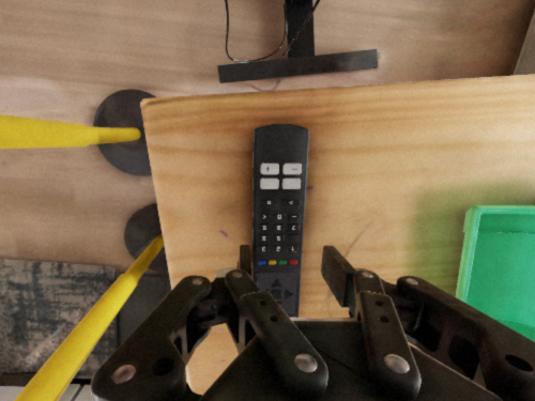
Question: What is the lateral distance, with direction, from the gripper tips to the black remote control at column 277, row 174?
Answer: left: 0.5 cm

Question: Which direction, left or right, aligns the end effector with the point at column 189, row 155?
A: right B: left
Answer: B

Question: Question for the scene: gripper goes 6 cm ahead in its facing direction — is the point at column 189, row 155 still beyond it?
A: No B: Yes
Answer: A

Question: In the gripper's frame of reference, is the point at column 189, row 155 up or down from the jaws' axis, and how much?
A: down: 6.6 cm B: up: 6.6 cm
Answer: B

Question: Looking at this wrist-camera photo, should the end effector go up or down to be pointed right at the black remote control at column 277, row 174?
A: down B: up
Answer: B

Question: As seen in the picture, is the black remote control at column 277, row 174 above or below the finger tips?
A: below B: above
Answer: B

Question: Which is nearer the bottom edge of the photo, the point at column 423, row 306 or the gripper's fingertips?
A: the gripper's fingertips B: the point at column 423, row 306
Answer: B

